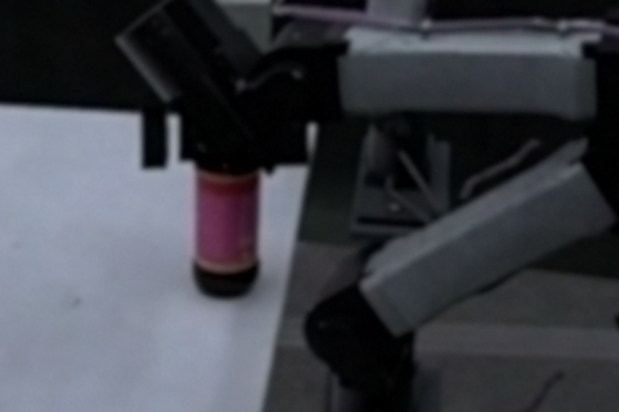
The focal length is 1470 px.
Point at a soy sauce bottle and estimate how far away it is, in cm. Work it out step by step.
Pixel: (238, 224)
Endpoints: (194, 234), (258, 234)
Size in pixels = 258 - 194 = 64 px
Real size ≈ 5.9 cm
Distance = focal length × real size / size in pixels = 1470 × 5.9 / 64 = 135.5 cm
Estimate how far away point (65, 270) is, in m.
1.401
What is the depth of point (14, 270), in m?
1.396
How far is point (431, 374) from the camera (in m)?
1.246
